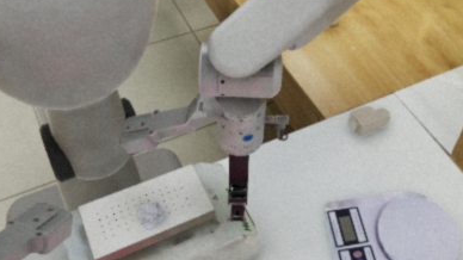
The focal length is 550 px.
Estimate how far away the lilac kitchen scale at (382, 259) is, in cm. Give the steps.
Real size ~ 21.6 cm
Edge pixels: (332, 251), (459, 232)
Apparent size = sqrt((459 - 332)**2 + (251 - 232)**2) = 128 px
Distance = focal length * real size / apparent size = 550 * 21.6 / 128 = 92.8 cm
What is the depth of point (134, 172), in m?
1.263
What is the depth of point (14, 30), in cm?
63.4
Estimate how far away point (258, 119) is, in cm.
63.6
